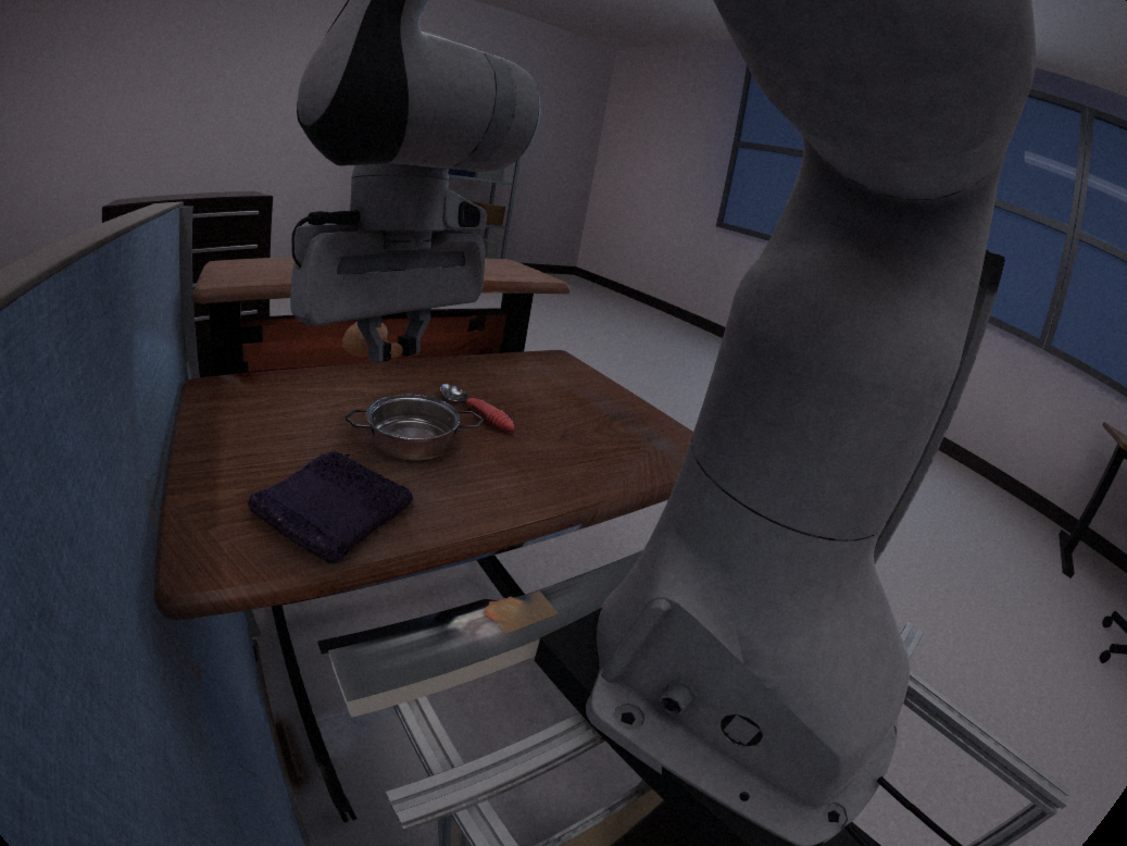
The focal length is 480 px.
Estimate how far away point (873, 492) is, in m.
0.156
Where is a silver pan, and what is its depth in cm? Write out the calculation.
Position in the image: (388, 420)
Opposite edges: (353, 427), (477, 427)
Apparent span = 477 - 353 = 124 px
Real span ≈ 13.0 cm
Distance from the camera = focal length · real span / apparent span = 480 · 13.0 / 124 = 50.3 cm
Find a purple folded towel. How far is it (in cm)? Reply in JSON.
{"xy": [341, 500], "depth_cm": 36.9}
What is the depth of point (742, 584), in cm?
18.4
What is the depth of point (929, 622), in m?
1.101
